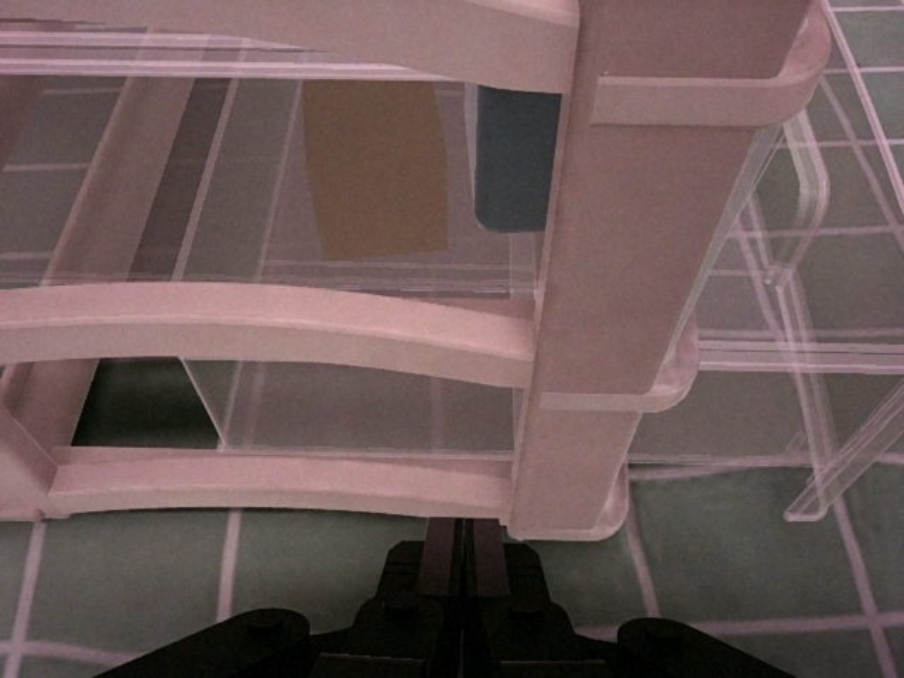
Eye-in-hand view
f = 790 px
Lining up with the spot at pixel (461, 473) — what's the left/right and up/down move for the gripper (centimeters)? A rough figure will do.
=> Move 0cm left and 1cm up to align with the spot at pixel (461, 473).
You're looking through the wrist camera. How would you move to aim straight at the spot at pixel (191, 483) (centimeters)? A rough figure will do.
=> About 6cm left and 1cm up.
What left-right shift would put the TCP in line with the spot at pixel (58, 370) (centimeters)? A rough figure will do.
=> About 11cm left.
How far forward until the jaws are level with the spot at pixel (461, 473) (centimeters)? A rough figure will do.
=> Close to 3cm.
Estimate the distance from the camera to the spot at pixel (58, 370). I need it in centimeters. A rough figure will do.
=> Its depth is about 20cm.
How much reach is still needed along the approach axis to get level with the spot at pixel (191, 483) (centimeters)? A rough figure will do.
=> Estimated 2cm.
